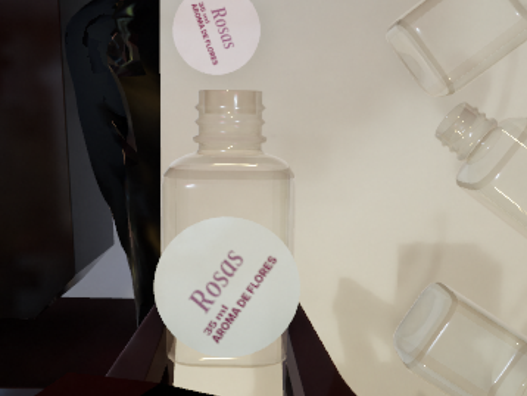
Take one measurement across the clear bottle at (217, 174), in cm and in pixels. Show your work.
True span ≈ 2.7 cm
Edges: (163, 174), (294, 174)
Apparent span = 294 - 163 = 131 px
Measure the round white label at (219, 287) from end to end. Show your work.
True span ≈ 3.0 cm
Edges: (154, 287), (300, 287)
Apparent span = 300 - 154 = 146 px
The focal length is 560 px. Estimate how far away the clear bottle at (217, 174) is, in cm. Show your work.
Distance = focal length × true span / apparent span = 560 × 2.7 / 131 = 11.5 cm
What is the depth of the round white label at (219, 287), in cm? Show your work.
Distance = focal length × true span / apparent span = 560 × 3.0 / 146 = 11.5 cm
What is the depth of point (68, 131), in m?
0.773
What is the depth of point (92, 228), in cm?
86.7
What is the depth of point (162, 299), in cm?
11.6
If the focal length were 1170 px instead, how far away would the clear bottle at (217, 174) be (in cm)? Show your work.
Distance = focal length × true span / apparent span = 1170 × 2.7 / 131 = 24.1 cm
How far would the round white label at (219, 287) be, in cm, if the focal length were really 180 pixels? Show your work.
Distance = focal length × true span / apparent span = 180 × 3.0 / 146 = 3.7 cm
